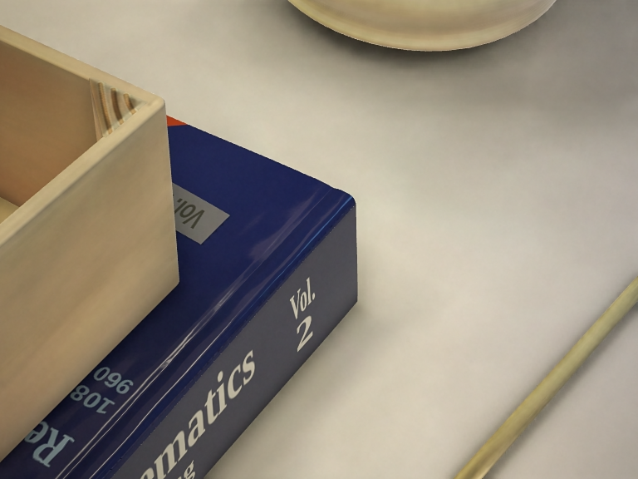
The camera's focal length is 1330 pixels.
(1) is the spot at pixel (122, 90) nearer to camera compared to the wooden skewer at (578, 357)
Solution: yes
(2) The spot at pixel (356, 24) and the spot at pixel (7, 86): which is further from the camera?
Solution: spot at pixel (356, 24)
(3) hey which is further back, the spot at pixel (117, 335) or the spot at pixel (336, 294)
Solution: spot at pixel (336, 294)
(4) I'd like the distance from the camera to the spot at pixel (184, 361). Give it in centimeters. No need to be exact.
Solution: 33
(5) What's the range from the camera to the spot at pixel (211, 217), in centimeters? No need to be exact.
Solution: 36
(6) Straight-line distance, the wooden skewer at (578, 357) to the spot at pixel (117, 335), in centimeters? No need to be exact.
Solution: 13
